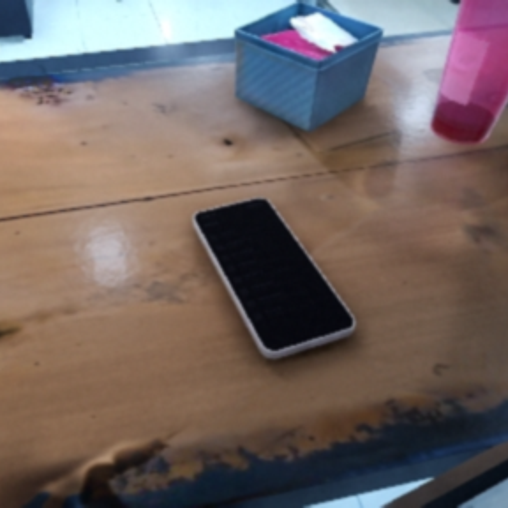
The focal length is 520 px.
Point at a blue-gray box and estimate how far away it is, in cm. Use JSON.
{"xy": [263, 74], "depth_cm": 58.8}
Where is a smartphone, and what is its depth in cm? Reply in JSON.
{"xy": [295, 290], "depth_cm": 40.6}
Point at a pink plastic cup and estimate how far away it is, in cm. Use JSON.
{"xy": [461, 99], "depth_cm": 52.9}
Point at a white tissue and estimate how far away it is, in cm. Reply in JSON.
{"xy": [314, 29], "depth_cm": 59.5}
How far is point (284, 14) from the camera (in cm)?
62.9
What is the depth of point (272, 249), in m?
0.439
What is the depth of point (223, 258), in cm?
43.2
